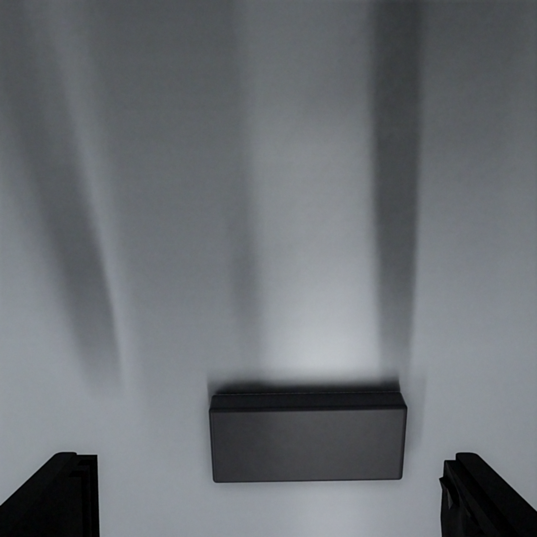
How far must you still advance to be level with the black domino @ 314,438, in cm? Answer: Roughly 3 centimetres.
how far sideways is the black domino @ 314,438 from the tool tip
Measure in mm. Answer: 10 millimetres right.
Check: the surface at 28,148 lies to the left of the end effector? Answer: Yes
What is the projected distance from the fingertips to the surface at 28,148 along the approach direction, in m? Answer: About 0.02 metres along the axis.
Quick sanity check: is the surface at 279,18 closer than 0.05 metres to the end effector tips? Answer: No
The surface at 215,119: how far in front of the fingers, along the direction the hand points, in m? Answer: Something like 0.02 metres.
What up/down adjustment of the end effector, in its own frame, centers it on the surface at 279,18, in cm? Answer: Go 8 centimetres up.
